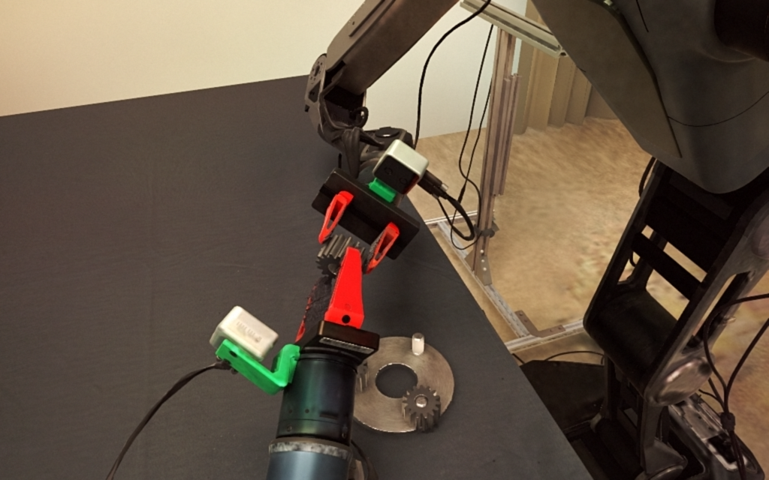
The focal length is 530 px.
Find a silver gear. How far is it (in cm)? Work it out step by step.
Pixel: (427, 415)
Edges: (421, 384), (421, 426)
Size in the image = 426 - 384 = 42 px
Actual size ≈ 4.4 cm
Distance from the camera = focal length × actual size / size in the image = 530 × 4.4 / 42 = 55.5 cm
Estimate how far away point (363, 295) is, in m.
0.76
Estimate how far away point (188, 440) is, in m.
0.58
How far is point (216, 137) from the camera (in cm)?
115.9
